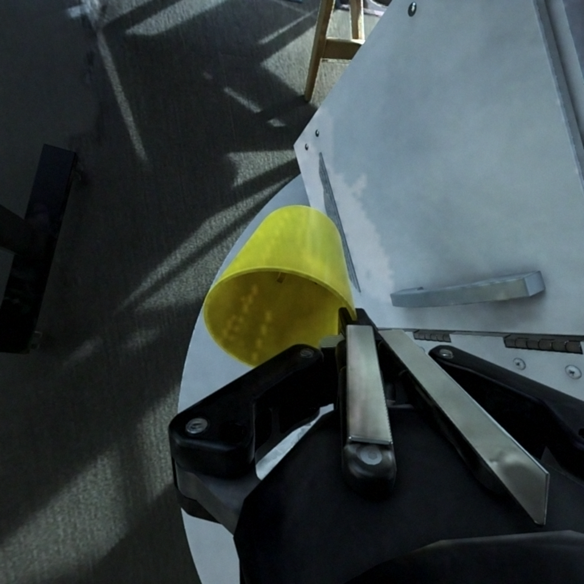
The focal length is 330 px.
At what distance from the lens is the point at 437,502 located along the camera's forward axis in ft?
0.220

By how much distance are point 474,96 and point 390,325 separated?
213 millimetres

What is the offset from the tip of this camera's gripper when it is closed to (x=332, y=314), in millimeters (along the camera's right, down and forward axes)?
(-6, -4, 25)

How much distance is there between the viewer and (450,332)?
0.286 metres

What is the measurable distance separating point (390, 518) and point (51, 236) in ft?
3.749

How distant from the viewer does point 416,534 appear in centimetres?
6.1

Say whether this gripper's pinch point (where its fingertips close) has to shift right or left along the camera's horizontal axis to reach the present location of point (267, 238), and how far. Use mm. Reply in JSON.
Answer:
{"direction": "left", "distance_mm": 43}

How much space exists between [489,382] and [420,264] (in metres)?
0.192

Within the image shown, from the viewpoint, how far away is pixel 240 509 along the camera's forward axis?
0.073 m

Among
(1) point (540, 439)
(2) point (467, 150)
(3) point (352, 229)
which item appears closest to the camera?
(1) point (540, 439)

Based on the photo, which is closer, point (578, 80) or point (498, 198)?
point (578, 80)

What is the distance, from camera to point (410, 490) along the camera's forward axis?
2.74 inches

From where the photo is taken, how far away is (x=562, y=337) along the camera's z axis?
0.203 m

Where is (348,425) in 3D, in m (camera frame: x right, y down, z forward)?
(0.013, 0.030, 0.074)

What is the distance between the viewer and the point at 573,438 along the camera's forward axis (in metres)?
0.082

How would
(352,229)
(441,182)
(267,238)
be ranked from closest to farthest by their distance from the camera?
(267,238) → (441,182) → (352,229)

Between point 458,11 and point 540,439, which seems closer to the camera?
point 540,439

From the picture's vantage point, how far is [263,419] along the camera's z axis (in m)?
0.107

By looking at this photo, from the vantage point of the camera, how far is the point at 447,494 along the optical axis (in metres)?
0.069

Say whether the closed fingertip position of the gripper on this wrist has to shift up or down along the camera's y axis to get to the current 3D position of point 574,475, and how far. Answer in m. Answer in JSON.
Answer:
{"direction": "down", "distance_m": 0.029}

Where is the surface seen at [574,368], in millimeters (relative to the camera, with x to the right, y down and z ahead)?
(165, 45, 191)

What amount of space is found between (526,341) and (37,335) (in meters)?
1.165

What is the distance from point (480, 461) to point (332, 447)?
32 mm

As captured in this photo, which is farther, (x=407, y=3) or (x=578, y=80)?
(x=407, y=3)

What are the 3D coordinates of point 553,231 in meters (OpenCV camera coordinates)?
(0.147, -0.034, 0.183)

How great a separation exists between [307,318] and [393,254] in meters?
0.145

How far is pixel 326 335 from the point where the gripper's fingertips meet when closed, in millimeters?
24
